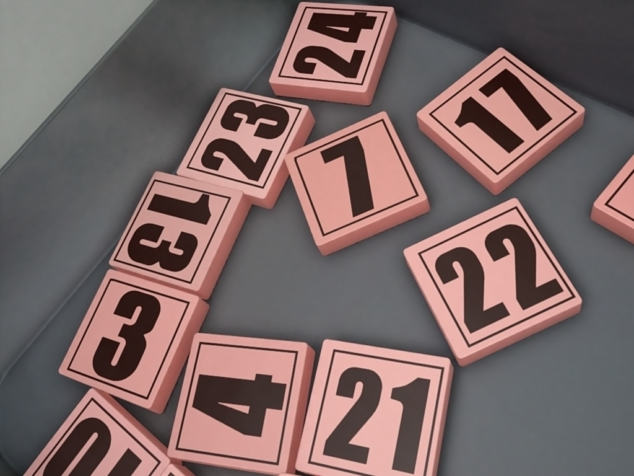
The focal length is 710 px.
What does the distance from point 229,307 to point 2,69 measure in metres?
0.138

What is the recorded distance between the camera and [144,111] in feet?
0.643

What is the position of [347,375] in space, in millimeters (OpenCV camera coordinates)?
(7, 31, 162)

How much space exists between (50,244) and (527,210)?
0.409ft

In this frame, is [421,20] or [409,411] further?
[421,20]

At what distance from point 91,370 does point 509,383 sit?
102 mm

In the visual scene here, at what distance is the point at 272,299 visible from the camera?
182 mm

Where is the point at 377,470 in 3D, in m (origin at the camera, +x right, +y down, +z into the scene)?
(0.013, 0.049, 0.151)

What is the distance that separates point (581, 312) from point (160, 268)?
105 millimetres

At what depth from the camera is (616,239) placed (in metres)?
0.166

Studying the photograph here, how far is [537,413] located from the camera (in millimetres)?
154

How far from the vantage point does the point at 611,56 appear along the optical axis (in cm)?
17.2

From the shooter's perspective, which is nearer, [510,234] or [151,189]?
[510,234]

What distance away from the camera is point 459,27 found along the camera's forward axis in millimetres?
199

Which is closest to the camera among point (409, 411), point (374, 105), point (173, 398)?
point (409, 411)

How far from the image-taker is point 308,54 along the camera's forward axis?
206mm

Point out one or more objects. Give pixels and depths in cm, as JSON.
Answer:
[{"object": "pink number tile", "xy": [119, 345], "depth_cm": 18.1}]

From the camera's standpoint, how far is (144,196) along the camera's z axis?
0.200 metres
